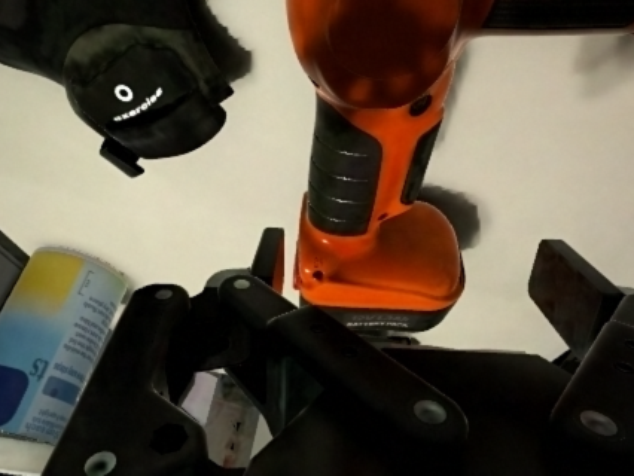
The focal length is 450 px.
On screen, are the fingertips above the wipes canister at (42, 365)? Yes.
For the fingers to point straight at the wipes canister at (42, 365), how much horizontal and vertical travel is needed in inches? Shift it 11.5 in left and 8.6 in down.
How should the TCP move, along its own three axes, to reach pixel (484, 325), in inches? It's 5.3 in right, 7.5 in down and 8.9 in forward in the gripper's frame.
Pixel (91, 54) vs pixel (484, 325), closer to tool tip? Pixel (91, 54) is nearest.
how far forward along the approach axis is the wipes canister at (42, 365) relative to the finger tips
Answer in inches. Close to 6.8 in.
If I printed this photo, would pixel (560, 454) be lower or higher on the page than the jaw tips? In the photo, pixel (560, 454) appears lower than the jaw tips.
